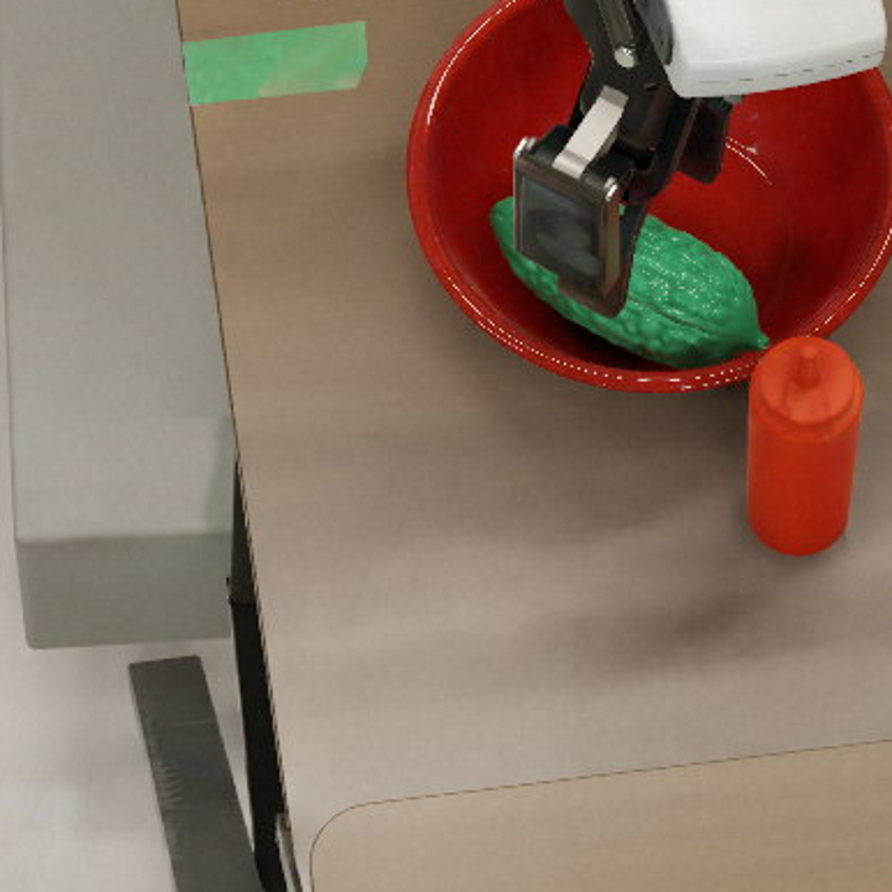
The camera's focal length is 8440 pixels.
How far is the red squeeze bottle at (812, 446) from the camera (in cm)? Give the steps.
Actual size ≈ 3.3 cm
Opposite edges: (749, 445), (857, 448)
Size in the image = √((857 − 749)² + (448 − 445)²) = 108 px
Distance = focal length × actual size / size in the image = 8440 × 3.3 / 108 = 257.9 cm
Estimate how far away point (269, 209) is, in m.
2.74
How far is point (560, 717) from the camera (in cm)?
264.8
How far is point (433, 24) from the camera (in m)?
2.77
